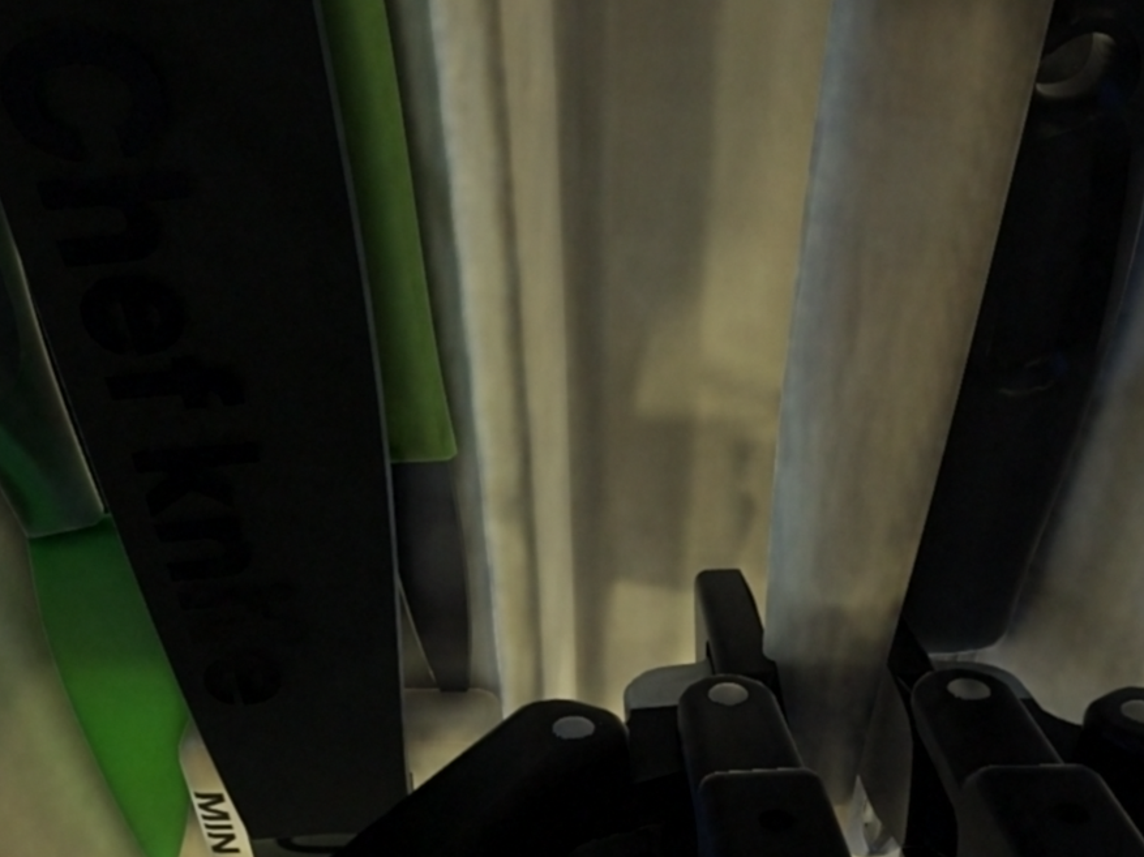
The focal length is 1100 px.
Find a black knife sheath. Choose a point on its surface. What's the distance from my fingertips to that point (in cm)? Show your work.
Where the fingertips would meet: at (781, 638), depth: about 17.4 cm
Black knife sheath: at (193, 127), depth: about 12.9 cm
Forward = object depth - fingertip depth = 12.9 - 17.4 = -4.5 cm
Right of the fingertips: about -7.4 cm
Down from the fingertips: about -6.4 cm
Total distance = sqrt(forward^2 + right^2 + down^2) = sqrt((-4.5)^2 + (-7.4)^2 + (-6.4)^2) = 10.8 cm
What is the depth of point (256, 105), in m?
0.128
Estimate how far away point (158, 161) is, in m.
0.131
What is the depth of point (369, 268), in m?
0.150
